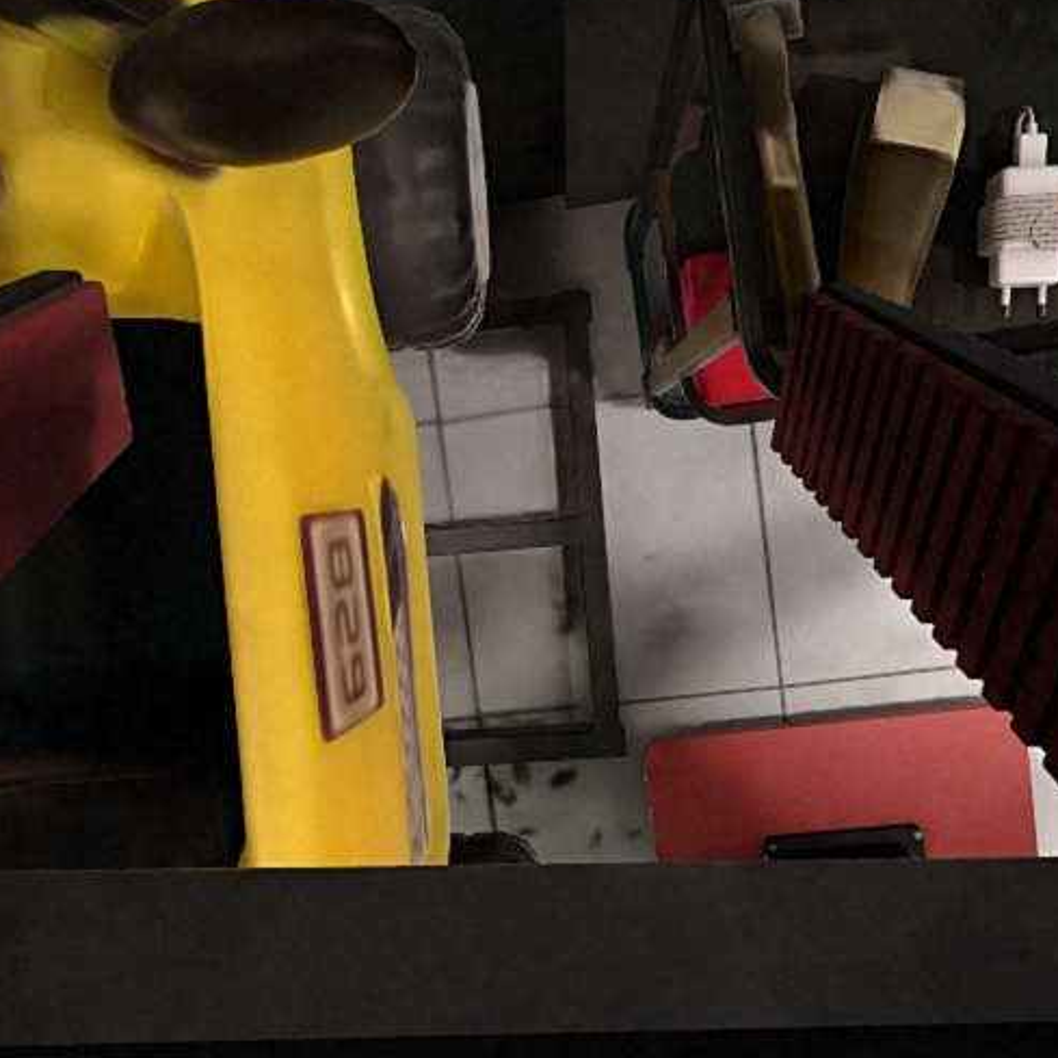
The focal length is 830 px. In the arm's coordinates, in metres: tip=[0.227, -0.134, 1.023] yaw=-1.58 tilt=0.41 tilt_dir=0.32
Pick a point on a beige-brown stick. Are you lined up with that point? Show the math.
Beige-brown stick: at (762, 44)
Spot straight below the gripper: (567, 436)
Offset right in the image ≈ 0.110 m
Offset up in the image ≈ 0.196 m
Image right, in the arm's axes = (cos(yaw), sin(yaw)) = (cos(-1.58), sin(-1.58)) = (-0.009, -1.000)
Image up, in the arm's axes = (-sin(yaw), cos(yaw)) = (1.000, -0.009)
Move = offset right * image right + offset up * image up = 0.110 * (-0.009, -1.000) + 0.196 * (1.000, -0.009) = (0.195, -0.112) m
New position = tip + move = (0.227, -0.134) + (0.195, -0.112) = (0.422, -0.246) m
Distance to move = sqrt(0.195^2 + (-0.112)^2) = 0.225 m
Lined up (within 0.02 m)? 0.225 >= 0.02, so no
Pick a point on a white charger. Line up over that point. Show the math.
White charger: at (1020, 213)
Spot straight below the gripper: (567, 436)
Offset right in the image ≈ 0.243 m
Offset up in the image ≈ 0.107 m
Image right, in the arm's axes = (cos(yaw), sin(yaw)) = (cos(-1.58), sin(-1.58)) = (-0.009, -1.000)
Image up, in the arm's axes = (-sin(yaw), cos(yaw)) = (1.000, -0.009)
Move = offset right * image right + offset up * image up = 0.243 * (-0.009, -1.000) + 0.107 * (1.000, -0.009) = (0.105, -0.244) m
New position = tip + move = (0.227, -0.134) + (0.105, -0.244) = (0.332, -0.378) m
Distance to move = sqrt(0.105^2 + (-0.244)^2) = 0.266 m
Lined up to begin with (within 0.02 m)? 0.266 >= 0.02, so no
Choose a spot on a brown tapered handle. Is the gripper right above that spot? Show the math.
Brown tapered handle: at (922, 115)
Spot straight below the gripper: (567, 436)
Offset right in the image ≈ 0.187 m
Offset up in the image ≈ 0.152 m
Image right, in the arm's axes = (cos(yaw), sin(yaw)) = (cos(-1.58), sin(-1.58)) = (-0.009, -1.000)
Image up, in the arm's axes = (-sin(yaw), cos(yaw)) = (1.000, -0.009)
Move = offset right * image right + offset up * image up = 0.187 * (-0.009, -1.000) + 0.152 * (1.000, -0.009) = (0.150, -0.188) m
New position = tip + move = (0.227, -0.134) + (0.150, -0.188) = (0.377, -0.322) m
Distance to move = sqrt(0.150^2 + (-0.188)^2) = 0.241 m
Lined up (within 0.02 m)? 0.241 >= 0.02, so no
